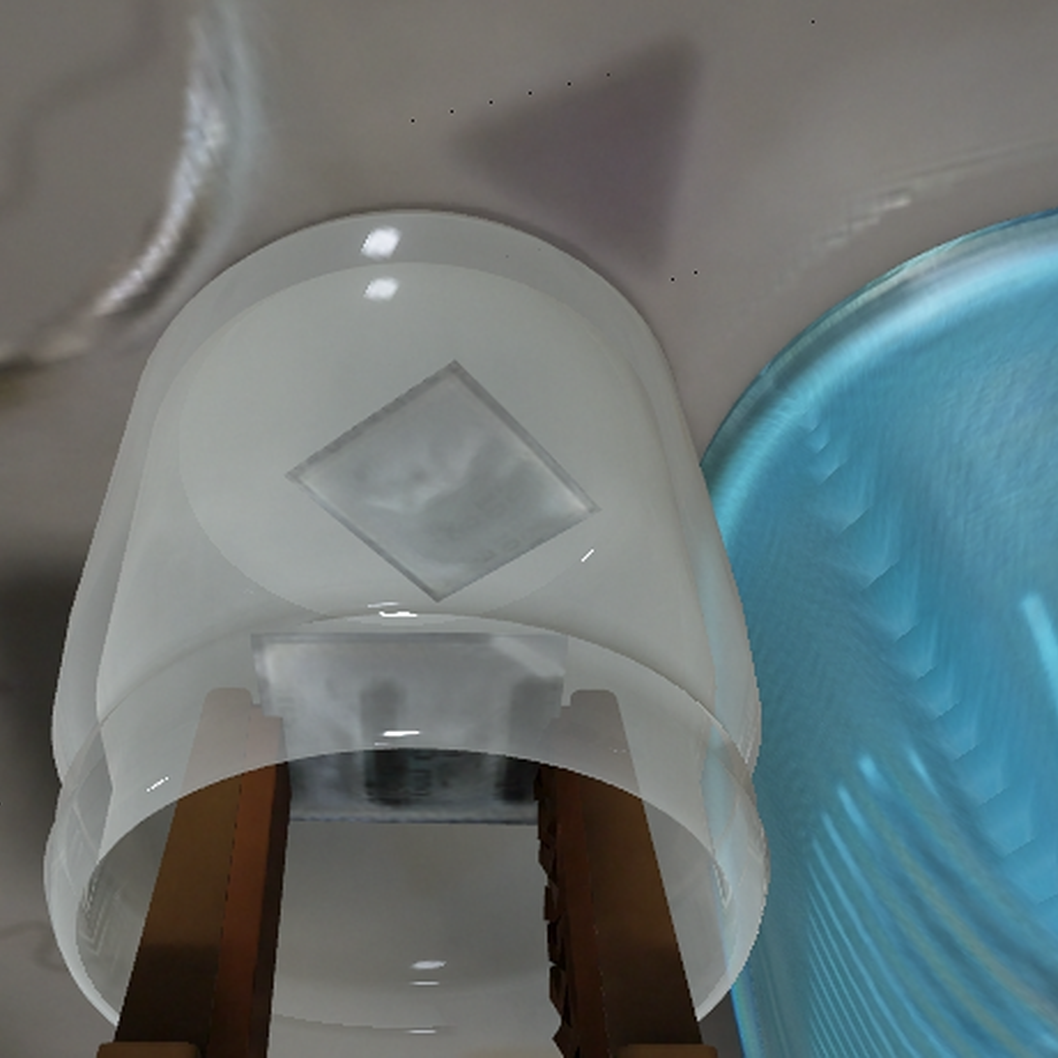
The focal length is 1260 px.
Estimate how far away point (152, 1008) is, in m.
0.096
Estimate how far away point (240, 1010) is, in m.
0.096
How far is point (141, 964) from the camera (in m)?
0.098
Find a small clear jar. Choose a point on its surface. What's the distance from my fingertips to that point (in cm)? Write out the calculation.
Where the fingertips would meet: at (411, 740), depth: about 12.2 cm
Small clear jar: at (307, 560), depth: about 9.8 cm
Forward = object depth - fingertip depth = 9.8 - 12.2 = -2.4 cm
Right of the fingertips: about -0.8 cm
Down from the fingertips: about -1.9 cm
Straight-line distance = sqrt(forward^2 + right^2 + down^2) = sqrt((-2.4)^2 + (-0.8)^2 + (-1.9)^2) = 3.2 cm
